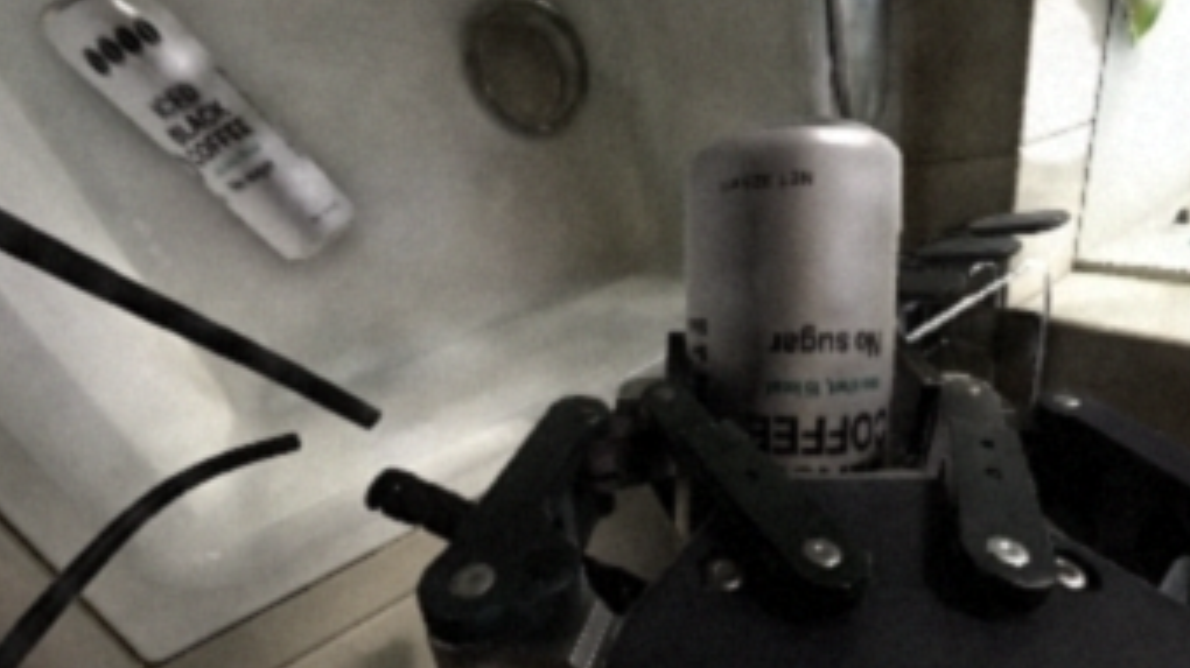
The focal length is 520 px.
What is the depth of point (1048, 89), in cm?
37.2
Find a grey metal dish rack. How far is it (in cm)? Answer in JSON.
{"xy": [1002, 334], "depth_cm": 42.0}
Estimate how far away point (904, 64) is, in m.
0.41
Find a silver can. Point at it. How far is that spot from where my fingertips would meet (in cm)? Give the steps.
Where the fingertips would meet: at (776, 355), depth ≈ 16.9 cm
Silver can: at (309, 204), depth ≈ 33.5 cm
Forward = object depth − fingertip depth = 33.5 − 16.9 = 16.6 cm
Right of the fingertips ≈ -26.4 cm
Down from the fingertips ≈ -9.9 cm
Total distance = √(forward² + right² + down²) = √(16.6² + (-26.4)² + (-9.9)²) = 32.7 cm
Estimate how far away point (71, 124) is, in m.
0.30
